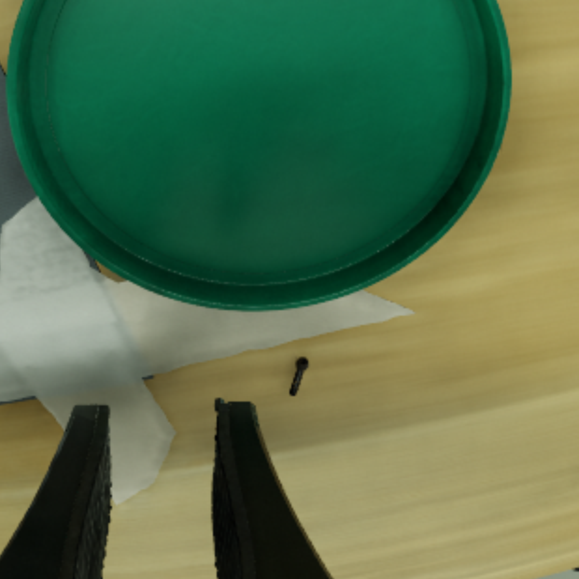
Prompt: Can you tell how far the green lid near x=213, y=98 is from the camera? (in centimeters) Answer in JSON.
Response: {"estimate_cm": 10.5}

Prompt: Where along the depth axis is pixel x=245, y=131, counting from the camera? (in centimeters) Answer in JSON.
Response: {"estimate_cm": 10.9}

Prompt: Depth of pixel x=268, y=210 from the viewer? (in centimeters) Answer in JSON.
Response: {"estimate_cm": 12.2}

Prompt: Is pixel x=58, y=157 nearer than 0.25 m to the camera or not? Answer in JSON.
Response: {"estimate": true}

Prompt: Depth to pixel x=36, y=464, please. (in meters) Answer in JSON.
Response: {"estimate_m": 0.177}

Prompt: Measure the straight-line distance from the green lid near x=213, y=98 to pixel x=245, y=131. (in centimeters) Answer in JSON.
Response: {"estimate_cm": 0.8}

